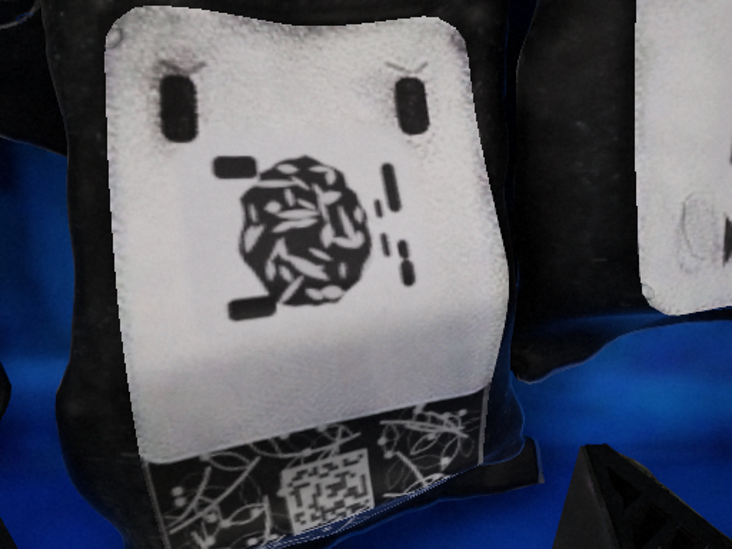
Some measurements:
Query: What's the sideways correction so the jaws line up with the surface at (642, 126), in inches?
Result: Just about 2.0 in right.
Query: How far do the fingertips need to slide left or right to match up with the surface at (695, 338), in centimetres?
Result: Approximately 8.3 cm right.
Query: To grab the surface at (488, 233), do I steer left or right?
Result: Right!
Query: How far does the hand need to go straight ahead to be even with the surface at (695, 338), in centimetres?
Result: 4.2 cm in the pointing direction.
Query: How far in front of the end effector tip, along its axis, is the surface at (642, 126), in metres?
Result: 0.018 m along the approach axis.
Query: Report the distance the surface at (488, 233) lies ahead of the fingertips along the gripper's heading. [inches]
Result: Roughly 0.7 in ahead of the tips.
